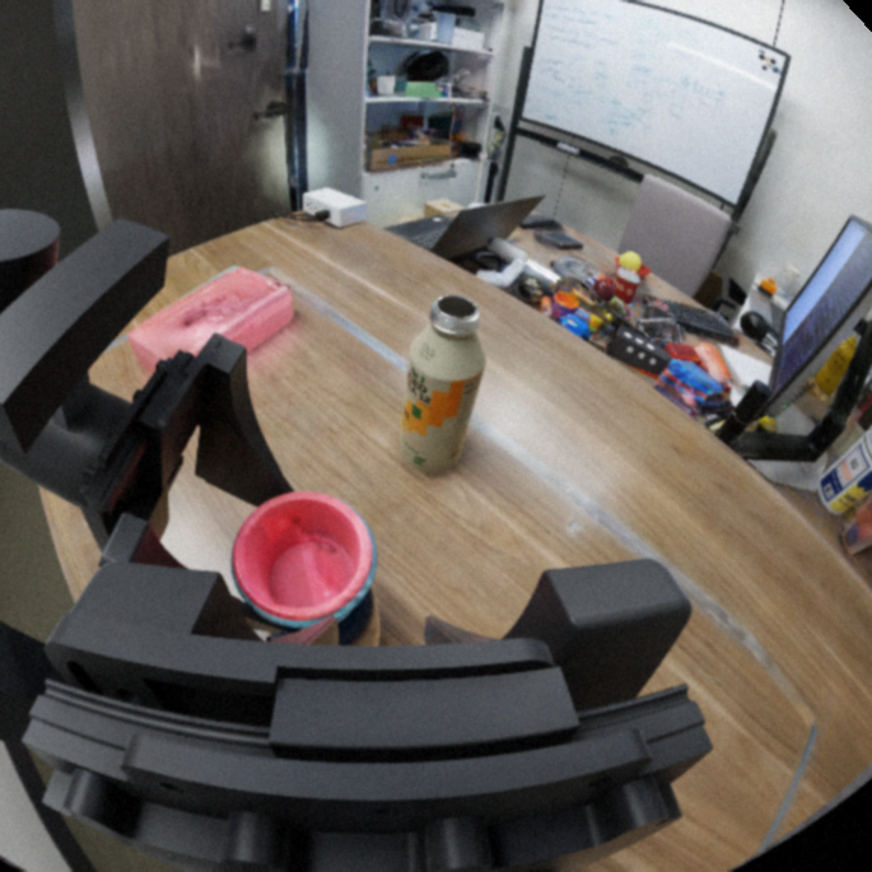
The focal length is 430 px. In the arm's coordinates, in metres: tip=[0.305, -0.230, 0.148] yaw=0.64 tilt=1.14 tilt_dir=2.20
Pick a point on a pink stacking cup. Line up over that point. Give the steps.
Pink stacking cup: pixel (306, 539)
Spot straight below the gripper: (374, 682)
Gap right in the image: about -0.042 m
Gap up in the image: about 0.071 m
Image right, in the arm's axes = (cos(yaw), sin(yaw)) = (cos(0.64), sin(0.64)) = (0.802, 0.597)
Image up, in the arm's axes = (-sin(yaw), cos(yaw)) = (-0.597, 0.802)
Move = gap right * image right + gap up * image up = -0.042 * (0.802, 0.597) + 0.071 * (-0.597, 0.802) = (-0.076, 0.032) m
Goal = tip + move = (0.305, -0.230) + (-0.076, 0.032) = (0.229, -0.198) m
Distance to move = sqrt((-0.076)^2 + 0.032^2) = 0.082 m
Lined up already (within 0.02 m)? 0.082 >= 0.02, so no
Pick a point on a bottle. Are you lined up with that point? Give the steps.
Bottle: pixel (450, 330)
Spot straight below the gripper: (374, 682)
Gap right in the image: about 0.054 m
Gap up in the image: about 0.220 m
Image right, in the arm's axes = (cos(yaw), sin(yaw)) = (cos(0.64), sin(0.64)) = (0.802, 0.597)
Image up, in the arm's axes = (-sin(yaw), cos(yaw)) = (-0.597, 0.802)
Move = gap right * image right + gap up * image up = 0.054 * (0.802, 0.597) + 0.220 * (-0.597, 0.802) = (-0.088, 0.209) m
Goal = tip + move = (0.305, -0.230) + (-0.088, 0.209) = (0.217, -0.021) m
Distance to move = sqrt((-0.088)^2 + 0.209^2) = 0.227 m
Lined up (within 0.02 m)? 0.227 >= 0.02, so no
